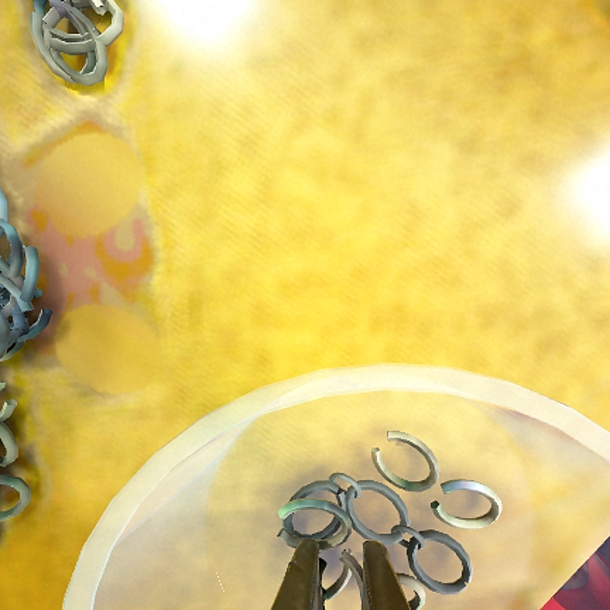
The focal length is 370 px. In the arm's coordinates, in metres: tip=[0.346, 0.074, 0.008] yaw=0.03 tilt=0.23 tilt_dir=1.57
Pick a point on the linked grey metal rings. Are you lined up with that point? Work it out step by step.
Linked grey metal rings: at (389, 493)
Going straight down, the gripper lands at: (340, 518)
Gap right in the picture: about 0.012 m
Gap up in the picture: about 0.011 m
Picture right, in the arm's axes = (cos(yaw), sin(yaw)) = (cos(0.03), sin(0.03)) = (1.000, 0.030)
Picture up, in the arm's axes = (-sin(yaw), cos(yaw)) = (-0.030, 1.000)
Move = gap right * picture right + gap up * picture up = 0.012 * (1.000, 0.030) + 0.011 * (-0.030, 1.000) = (0.012, 0.011) m
Goal = tip + move = (0.346, 0.074) + (0.012, 0.011) = (0.358, 0.085) m
Distance to move = sqrt(0.012^2 + 0.011^2) = 0.016 m
Lined up (within 0.02 m)? 0.016 < 0.02, so yes
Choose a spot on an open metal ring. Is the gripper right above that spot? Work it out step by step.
Open metal ring: at (458, 482)
Going straight down, the gripper lands at: (340, 518)
Gap right in the picture: about 0.029 m
Gap up in the picture: about 0.015 m
Picture right, in the arm's axes = (cos(yaw), sin(yaw)) = (cos(0.03), sin(0.03)) = (1.000, 0.030)
Picture up, in the arm's axes = (-sin(yaw), cos(yaw)) = (-0.030, 1.000)
Move = gap right * picture right + gap up * picture up = 0.029 * (1.000, 0.030) + 0.015 * (-0.030, 1.000) = (0.029, 0.016) m
Goal = tip + move = (0.346, 0.074) + (0.029, 0.016) = (0.375, 0.090) m
Distance to move = sqrt(0.029^2 + 0.016^2) = 0.033 m
Lined up (within 0.02 m)? 0.033 >= 0.02, so no
